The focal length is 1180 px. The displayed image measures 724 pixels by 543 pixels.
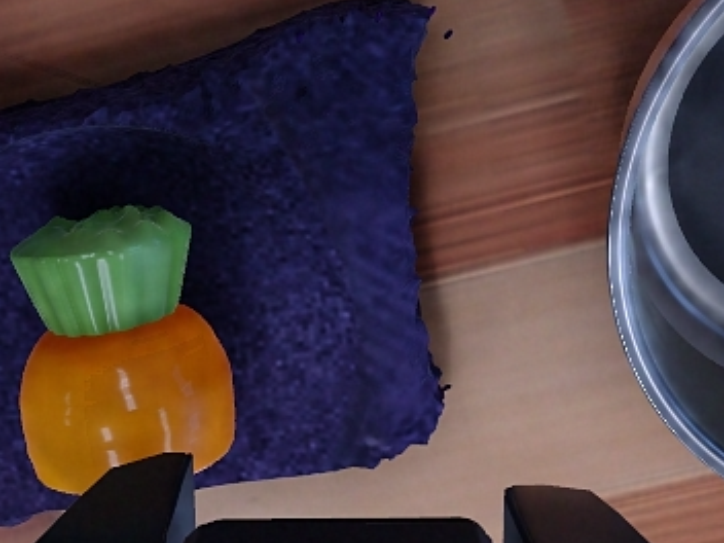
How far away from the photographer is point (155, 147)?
0.709 feet

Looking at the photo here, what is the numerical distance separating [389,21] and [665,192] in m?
0.074

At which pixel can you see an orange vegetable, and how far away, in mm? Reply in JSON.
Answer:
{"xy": [107, 369], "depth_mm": 195}

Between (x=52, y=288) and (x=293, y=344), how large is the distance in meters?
0.053

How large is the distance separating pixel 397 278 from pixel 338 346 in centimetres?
1.8

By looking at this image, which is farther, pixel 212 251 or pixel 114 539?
pixel 212 251

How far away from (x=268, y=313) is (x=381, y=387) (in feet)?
0.087

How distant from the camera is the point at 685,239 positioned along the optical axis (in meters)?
0.242

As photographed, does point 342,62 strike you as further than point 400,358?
No

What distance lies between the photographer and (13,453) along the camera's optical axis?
9.34 inches

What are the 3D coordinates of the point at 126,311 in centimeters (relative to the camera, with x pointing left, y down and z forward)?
(4.0, 0.7, 19.8)

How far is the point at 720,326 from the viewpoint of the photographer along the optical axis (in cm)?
24.6

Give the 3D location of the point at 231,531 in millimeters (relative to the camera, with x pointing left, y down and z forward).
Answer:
(12, 23, 106)

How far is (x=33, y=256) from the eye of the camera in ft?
0.640

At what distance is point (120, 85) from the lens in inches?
8.72

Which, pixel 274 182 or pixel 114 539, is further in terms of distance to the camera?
pixel 274 182

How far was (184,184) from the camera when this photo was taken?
22.1cm

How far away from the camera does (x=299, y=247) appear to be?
22.5 cm
